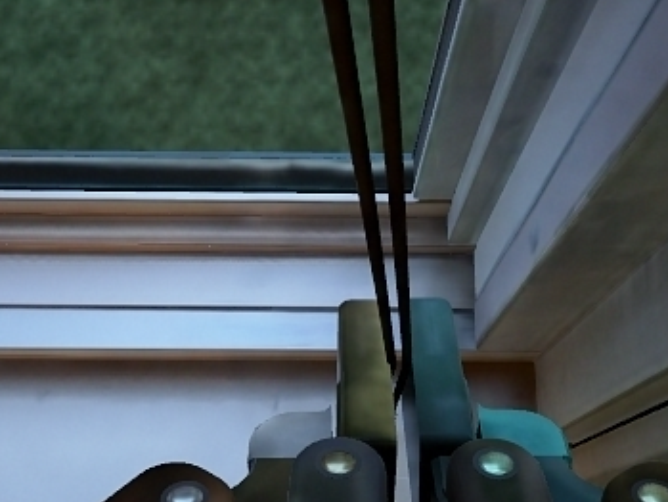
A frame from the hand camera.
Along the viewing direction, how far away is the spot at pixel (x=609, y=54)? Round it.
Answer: 9 in
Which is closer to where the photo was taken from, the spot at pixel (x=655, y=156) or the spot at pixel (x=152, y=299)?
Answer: The spot at pixel (x=655, y=156)
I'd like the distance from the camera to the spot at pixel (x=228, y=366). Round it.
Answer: 16 in
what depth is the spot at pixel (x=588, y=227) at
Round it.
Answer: 10 in
